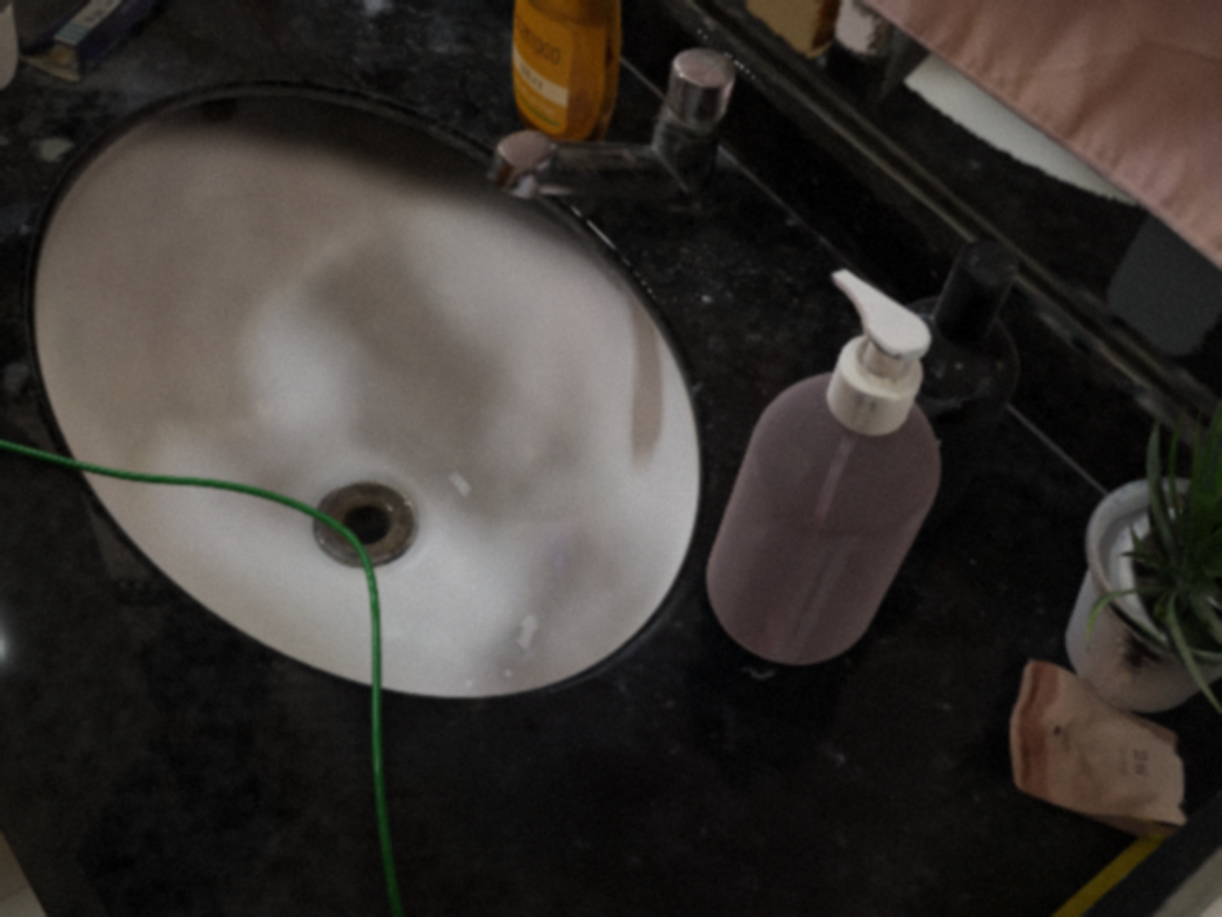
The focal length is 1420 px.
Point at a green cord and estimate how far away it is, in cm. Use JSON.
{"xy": [41, 453], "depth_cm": 61.6}
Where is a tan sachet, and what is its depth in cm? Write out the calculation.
Pixel: (1121, 763)
Edge pixels: (1010, 717), (1183, 784)
Size in pixels = √((1183 - 1010)² + (784 - 717)²) = 186 px
Physical size ≈ 7.1 cm
Distance from the camera = focal length × physical size / size in pixels = 1420 × 7.1 / 186 = 54.2 cm
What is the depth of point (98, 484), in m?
0.70
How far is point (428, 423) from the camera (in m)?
0.83
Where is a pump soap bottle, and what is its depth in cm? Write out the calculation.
Pixel: (862, 503)
Edge pixels: (733, 492), (905, 553)
Size in pixels = √((905 - 733)² + (553 - 492)²) = 182 px
Physical size ≈ 6.9 cm
Distance from the camera = focal length × physical size / size in pixels = 1420 × 6.9 / 182 = 53.8 cm
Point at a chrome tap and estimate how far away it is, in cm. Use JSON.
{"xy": [663, 163], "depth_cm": 72.4}
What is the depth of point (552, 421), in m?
0.80
